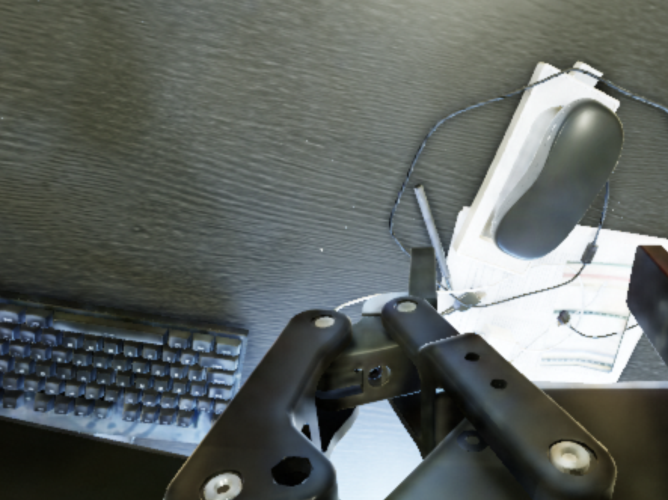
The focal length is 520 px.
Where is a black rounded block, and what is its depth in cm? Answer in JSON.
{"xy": [578, 163], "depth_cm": 50.3}
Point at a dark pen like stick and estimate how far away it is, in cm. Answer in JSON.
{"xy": [432, 229], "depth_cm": 56.7}
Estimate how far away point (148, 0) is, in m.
0.436
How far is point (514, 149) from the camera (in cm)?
53.2
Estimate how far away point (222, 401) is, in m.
0.601
